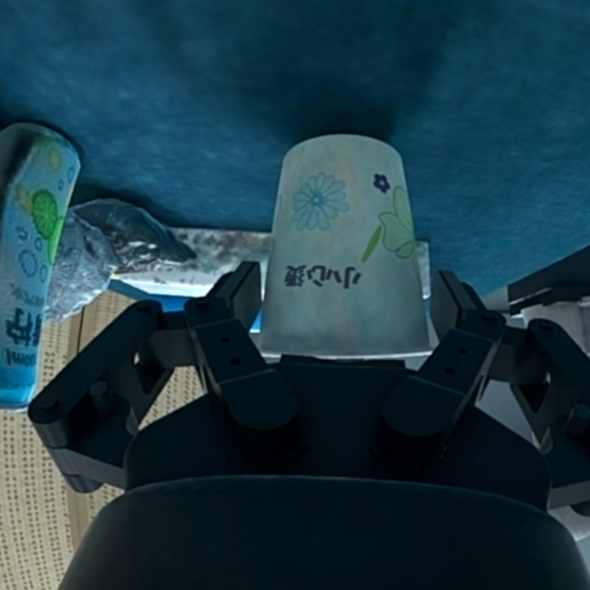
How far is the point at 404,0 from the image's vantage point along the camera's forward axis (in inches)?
3.23

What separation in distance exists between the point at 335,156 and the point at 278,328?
65 mm

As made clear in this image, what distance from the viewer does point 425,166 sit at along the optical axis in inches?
7.04

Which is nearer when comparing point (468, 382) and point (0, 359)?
point (468, 382)

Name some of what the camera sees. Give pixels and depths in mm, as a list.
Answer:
- blue drink can [33, 192]: 152 mm
- white paper cup [347, 273]: 119 mm

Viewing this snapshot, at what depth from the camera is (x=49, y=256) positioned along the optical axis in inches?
6.70

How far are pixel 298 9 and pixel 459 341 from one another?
107 mm

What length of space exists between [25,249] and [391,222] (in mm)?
169

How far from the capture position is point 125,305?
40.31 inches

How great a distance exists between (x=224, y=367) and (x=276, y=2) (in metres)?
0.10

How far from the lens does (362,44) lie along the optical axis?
0.10m

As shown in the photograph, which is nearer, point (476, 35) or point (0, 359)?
point (476, 35)

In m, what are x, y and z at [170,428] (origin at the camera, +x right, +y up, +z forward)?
(-0.025, -0.027, 0.069)

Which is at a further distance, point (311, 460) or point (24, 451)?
point (24, 451)

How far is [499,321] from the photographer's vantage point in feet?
0.33

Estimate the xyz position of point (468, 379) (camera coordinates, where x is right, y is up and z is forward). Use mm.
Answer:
(35, -19, 71)

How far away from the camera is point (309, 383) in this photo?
0.08m

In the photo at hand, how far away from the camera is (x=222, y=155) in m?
0.19
